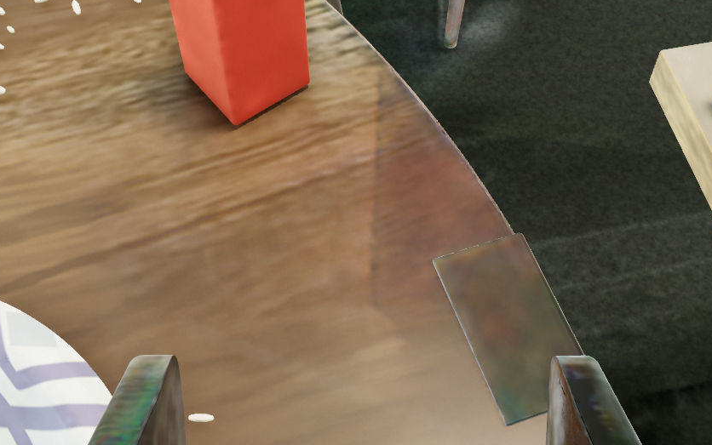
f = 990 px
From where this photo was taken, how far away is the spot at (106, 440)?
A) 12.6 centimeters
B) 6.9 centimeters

A)

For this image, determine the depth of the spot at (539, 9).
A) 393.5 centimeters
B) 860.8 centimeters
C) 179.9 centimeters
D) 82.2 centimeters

C)

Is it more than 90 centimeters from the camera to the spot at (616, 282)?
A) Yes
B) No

A)

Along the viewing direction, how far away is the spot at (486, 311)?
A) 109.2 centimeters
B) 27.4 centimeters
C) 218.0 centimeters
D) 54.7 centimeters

B)

